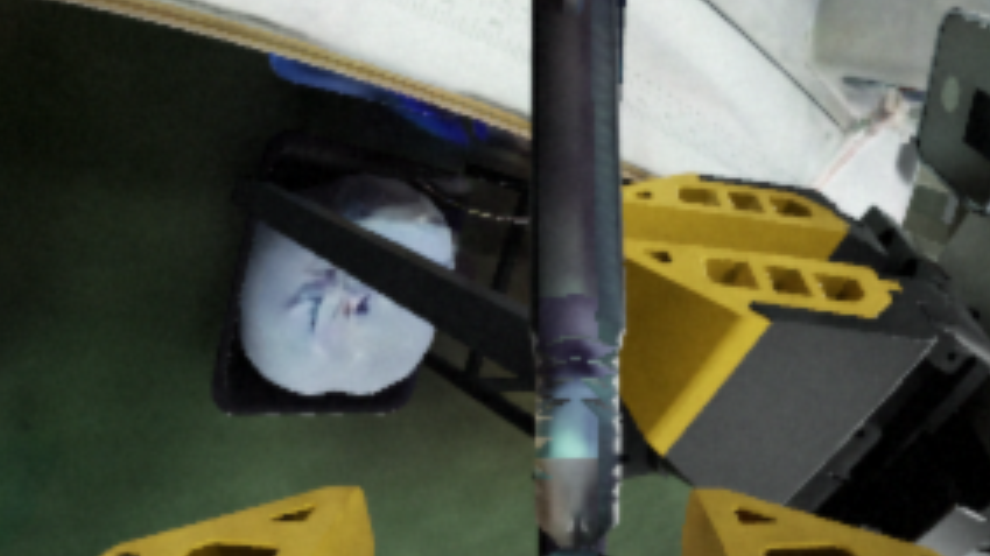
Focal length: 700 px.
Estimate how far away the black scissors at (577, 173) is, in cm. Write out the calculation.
True size ≈ 1.2 cm
Edges: (531, 173), (621, 173)
Apparent size = 621 − 531 = 90 px
Distance = focal length × true size ÷ apparent size = 700 × 1.2 ÷ 90 = 9.3 cm
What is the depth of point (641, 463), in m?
0.432
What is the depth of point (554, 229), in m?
0.088
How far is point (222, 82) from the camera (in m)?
0.880
